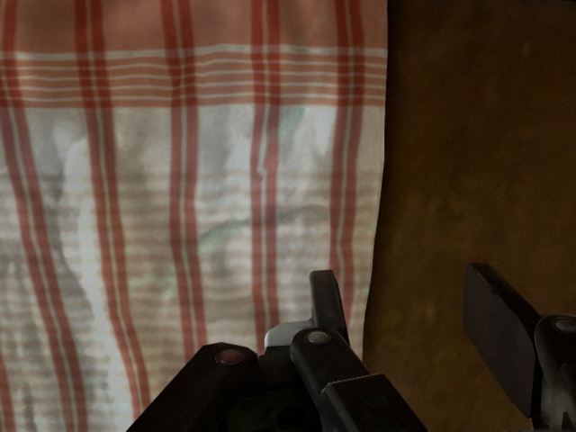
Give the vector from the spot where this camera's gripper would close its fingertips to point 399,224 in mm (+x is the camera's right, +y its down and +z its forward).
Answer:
(10, -20, 48)

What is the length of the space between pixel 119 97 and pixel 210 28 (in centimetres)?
3.9

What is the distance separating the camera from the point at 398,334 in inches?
9.03

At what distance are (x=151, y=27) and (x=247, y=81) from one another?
1.40 inches

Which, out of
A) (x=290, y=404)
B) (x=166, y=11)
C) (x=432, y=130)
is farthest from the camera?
(x=432, y=130)

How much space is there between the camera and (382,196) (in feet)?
0.699

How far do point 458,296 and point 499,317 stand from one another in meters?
0.086

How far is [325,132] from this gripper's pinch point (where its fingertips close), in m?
0.063

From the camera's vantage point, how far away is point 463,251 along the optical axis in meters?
0.220

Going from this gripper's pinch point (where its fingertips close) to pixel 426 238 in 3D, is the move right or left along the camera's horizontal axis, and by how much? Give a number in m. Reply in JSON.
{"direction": "right", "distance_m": 0.020}

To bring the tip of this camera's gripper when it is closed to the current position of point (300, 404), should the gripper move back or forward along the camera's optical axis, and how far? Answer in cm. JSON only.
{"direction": "back", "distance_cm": 5.2}

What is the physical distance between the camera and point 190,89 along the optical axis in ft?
0.633

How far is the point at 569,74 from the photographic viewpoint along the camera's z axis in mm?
202

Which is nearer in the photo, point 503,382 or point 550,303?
point 503,382

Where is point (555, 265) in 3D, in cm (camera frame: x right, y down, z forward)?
(10.5, 1.9, 22.2)

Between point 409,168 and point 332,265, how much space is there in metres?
0.046

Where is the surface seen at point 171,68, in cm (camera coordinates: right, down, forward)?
(-3.9, -4.9, 19.1)

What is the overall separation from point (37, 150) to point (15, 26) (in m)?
0.041

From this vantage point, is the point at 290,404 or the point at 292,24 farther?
the point at 292,24

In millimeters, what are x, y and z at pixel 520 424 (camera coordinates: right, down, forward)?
(99, 89, 243)

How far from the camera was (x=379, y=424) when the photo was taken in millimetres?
86

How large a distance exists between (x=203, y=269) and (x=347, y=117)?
76 mm

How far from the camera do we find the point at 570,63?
201mm

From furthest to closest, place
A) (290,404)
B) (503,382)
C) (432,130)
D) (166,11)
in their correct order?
(432,130)
(166,11)
(503,382)
(290,404)

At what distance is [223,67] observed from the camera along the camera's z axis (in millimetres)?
191

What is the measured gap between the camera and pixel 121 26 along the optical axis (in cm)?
18.7
